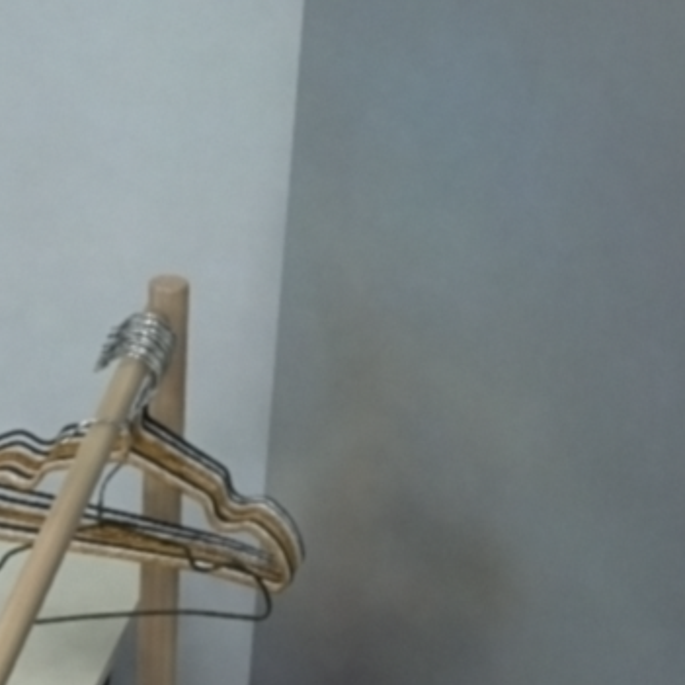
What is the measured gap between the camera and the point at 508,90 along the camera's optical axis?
151.76 inches

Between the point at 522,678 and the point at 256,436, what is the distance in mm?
377

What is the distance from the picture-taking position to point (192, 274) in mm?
4178

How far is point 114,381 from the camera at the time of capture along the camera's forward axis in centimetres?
384.4

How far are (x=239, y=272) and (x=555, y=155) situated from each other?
0.437m

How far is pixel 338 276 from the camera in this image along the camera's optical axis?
13.421 feet

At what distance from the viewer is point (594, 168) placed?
378.5cm

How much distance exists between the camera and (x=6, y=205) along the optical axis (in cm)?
418.6

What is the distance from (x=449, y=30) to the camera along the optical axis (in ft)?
12.801

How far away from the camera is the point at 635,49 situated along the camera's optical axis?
371.7cm

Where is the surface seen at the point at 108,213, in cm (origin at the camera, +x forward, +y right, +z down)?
(417.0, -19.8, -10.9)

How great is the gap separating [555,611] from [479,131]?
0.389 m

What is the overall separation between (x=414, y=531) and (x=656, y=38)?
0.567 metres

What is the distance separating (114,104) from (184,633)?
0.496 m

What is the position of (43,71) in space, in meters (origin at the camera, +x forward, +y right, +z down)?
(4.129, -0.250, -0.227)

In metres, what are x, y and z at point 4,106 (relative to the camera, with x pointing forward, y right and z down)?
(4.149, -0.284, -0.199)

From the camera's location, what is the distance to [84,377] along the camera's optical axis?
13.902 ft
